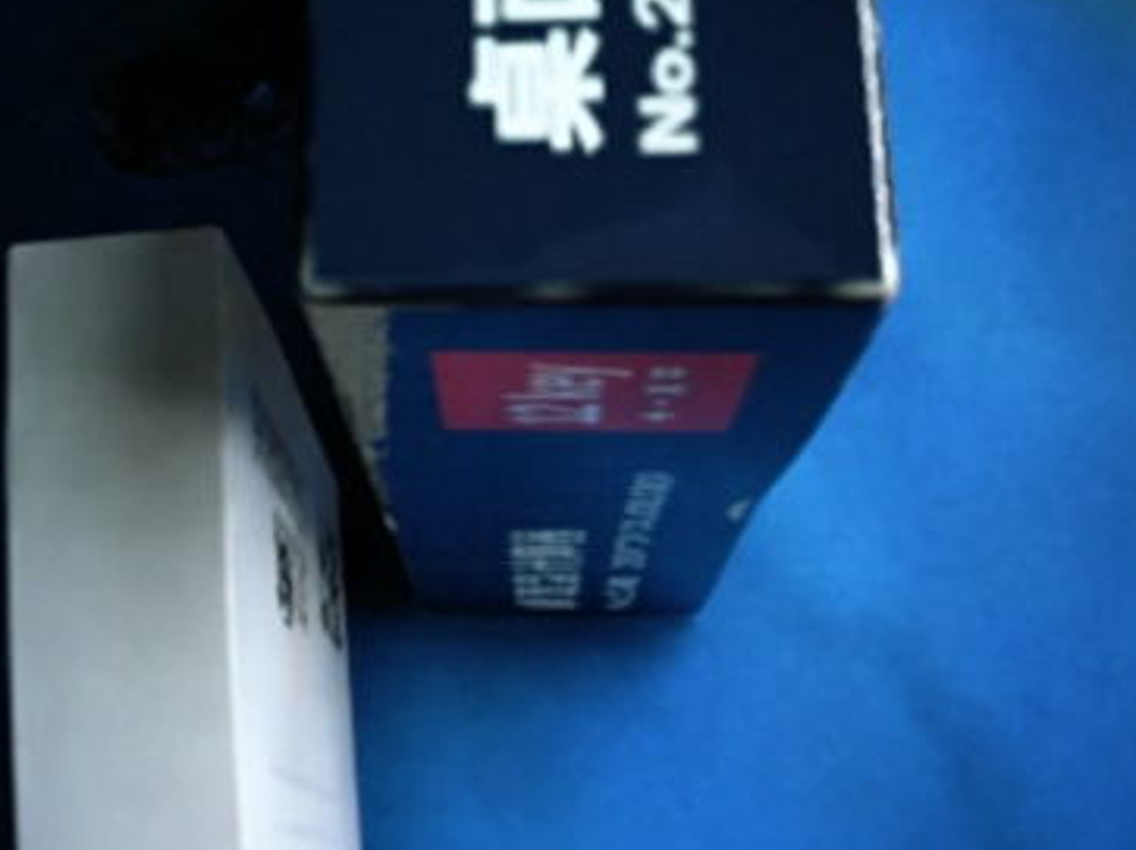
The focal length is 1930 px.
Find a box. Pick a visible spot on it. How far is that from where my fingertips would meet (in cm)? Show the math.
Where the fingertips would meet: pixel (605, 748), depth ≈ 7.9 cm
Box: pixel (478, 164), depth ≈ 11.5 cm
Ahead = object depth − fingertip depth = 11.5 − 7.9 = 3.6 cm
Right of the fingertips ≈ -0.6 cm
Down from the fingertips ≈ -2.8 cm
Straight-line distance = √(ahead² + right² + down²) = √(3.6² + (-0.6)² + (-2.8)²) = 4.6 cm
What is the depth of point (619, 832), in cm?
23.8
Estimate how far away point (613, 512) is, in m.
0.179
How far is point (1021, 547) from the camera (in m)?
0.246
